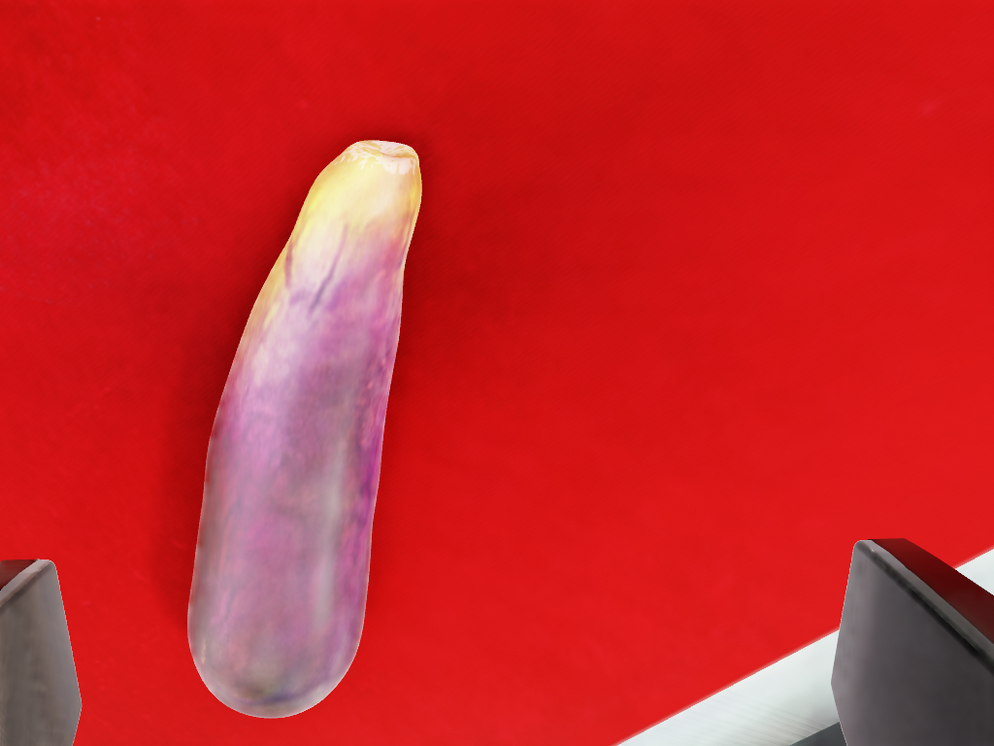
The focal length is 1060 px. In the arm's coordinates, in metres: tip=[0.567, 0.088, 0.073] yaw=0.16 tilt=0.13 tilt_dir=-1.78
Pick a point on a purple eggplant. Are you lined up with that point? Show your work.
Purple eggplant: pixel (319, 319)
Going straight down, the gripper lands at: (486, 189)
Error right in the image ≈ -0.033 m
Error up in the image ≈ -0.015 m
Image right, in the arm's axes = (cos(yaw), sin(yaw)) = (cos(0.16), sin(0.16)) = (0.987, 0.159)
Image up, in the arm's axes = (-sin(yaw), cos(yaw)) = (-0.159, 0.987)
Move = error right × image right + error up × image up = -0.033 × (0.987, 0.159) + (-0.015) × (-0.159, 0.987) = (-0.030, -0.020) m
Goal = tip + move = (0.567, 0.088) + (-0.030, -0.020) = (0.537, 0.068) m
Distance to move = √((-0.030)² + (-0.020)²) = 0.036 m
Lined up (within 0.02 m)? 0.036 ≥ 0.02, so no
